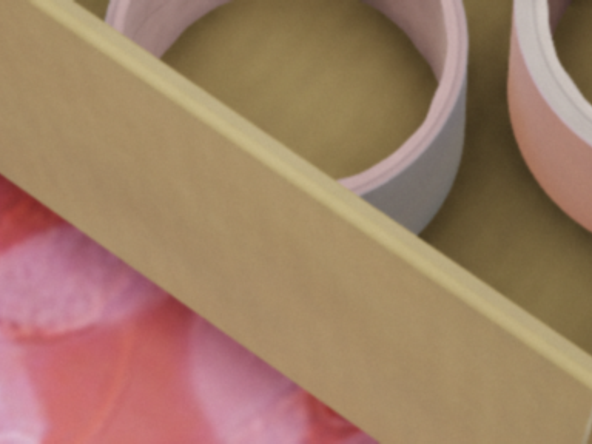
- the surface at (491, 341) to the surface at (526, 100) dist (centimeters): 19
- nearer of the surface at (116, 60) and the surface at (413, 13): surface at (116, 60)
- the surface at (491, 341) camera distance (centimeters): 53
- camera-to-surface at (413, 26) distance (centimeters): 75
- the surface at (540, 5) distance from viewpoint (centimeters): 70
